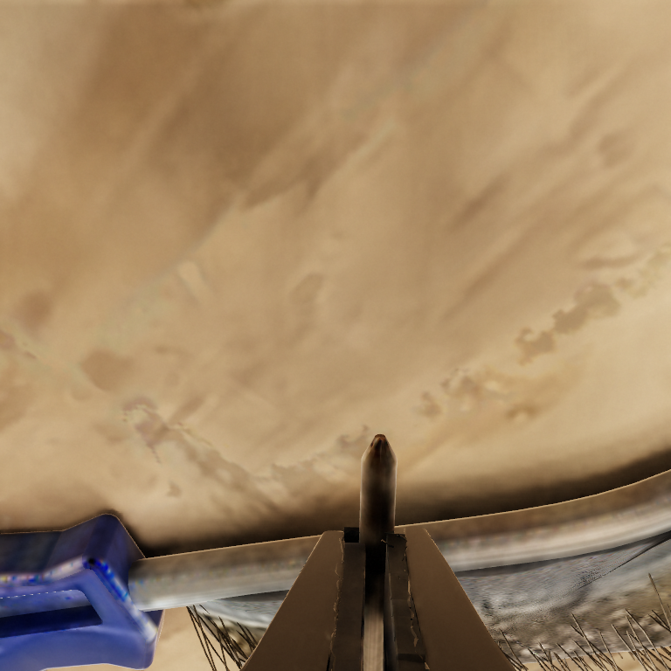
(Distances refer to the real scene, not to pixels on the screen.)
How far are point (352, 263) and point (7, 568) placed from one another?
98 millimetres

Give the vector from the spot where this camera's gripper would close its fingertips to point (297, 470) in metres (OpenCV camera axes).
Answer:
(-0.013, -0.002, 0.058)

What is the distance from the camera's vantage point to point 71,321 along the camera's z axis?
0.137m

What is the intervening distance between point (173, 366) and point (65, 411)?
25 millimetres

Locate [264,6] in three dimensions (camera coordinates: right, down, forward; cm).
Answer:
(-1.0, -4.7, 10.7)

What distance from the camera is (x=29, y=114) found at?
117 mm

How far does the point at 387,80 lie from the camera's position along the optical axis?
0.112 meters

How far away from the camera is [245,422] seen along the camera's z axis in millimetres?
149

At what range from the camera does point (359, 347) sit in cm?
13.8

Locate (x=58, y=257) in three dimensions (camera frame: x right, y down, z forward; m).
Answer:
(-0.048, -0.013, 0.130)

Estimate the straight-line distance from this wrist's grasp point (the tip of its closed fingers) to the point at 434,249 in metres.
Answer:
0.055

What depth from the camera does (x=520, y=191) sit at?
121mm

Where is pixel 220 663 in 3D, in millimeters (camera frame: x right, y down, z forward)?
(-29, 84, 192)

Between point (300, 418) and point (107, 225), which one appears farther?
point (300, 418)

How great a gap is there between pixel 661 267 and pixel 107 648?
0.453 feet

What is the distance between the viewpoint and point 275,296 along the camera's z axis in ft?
0.436

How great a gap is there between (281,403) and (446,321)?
0.117ft

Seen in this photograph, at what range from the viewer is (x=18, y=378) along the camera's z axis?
14.5 cm

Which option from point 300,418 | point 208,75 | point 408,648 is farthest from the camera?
point 300,418

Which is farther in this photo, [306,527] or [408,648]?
[306,527]

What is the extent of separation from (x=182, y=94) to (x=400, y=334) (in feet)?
0.180

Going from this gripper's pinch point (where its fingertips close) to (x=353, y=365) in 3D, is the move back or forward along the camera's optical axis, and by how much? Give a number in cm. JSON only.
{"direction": "forward", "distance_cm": 4.3}

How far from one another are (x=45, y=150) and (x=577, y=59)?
82 millimetres

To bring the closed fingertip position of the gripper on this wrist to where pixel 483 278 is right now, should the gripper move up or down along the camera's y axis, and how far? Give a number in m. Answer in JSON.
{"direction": "up", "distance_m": 0.040}

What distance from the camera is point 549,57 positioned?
0.109 m

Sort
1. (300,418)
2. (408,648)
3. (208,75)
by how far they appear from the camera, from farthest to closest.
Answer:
1. (300,418)
2. (208,75)
3. (408,648)
